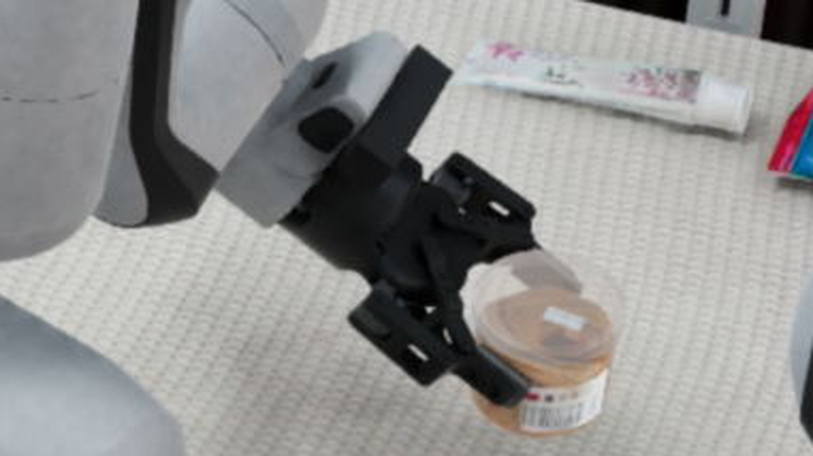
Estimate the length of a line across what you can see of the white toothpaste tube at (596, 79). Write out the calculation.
Physical size: about 15.3 cm
Edge pixels: (467, 56), (697, 98)
Size in the image = sqrt((697 - 467)^2 + (98 - 56)^2) = 234 px
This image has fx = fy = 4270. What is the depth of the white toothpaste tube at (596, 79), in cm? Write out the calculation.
Depth = focal length * physical size / size in the image = 4270 * 15.3 / 234 = 279.2 cm
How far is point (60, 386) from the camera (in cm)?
190.9
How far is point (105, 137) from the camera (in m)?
1.87
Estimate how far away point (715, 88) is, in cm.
262.6
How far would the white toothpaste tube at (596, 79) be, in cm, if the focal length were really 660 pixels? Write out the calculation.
Depth = focal length * physical size / size in the image = 660 * 15.3 / 234 = 43.2 cm
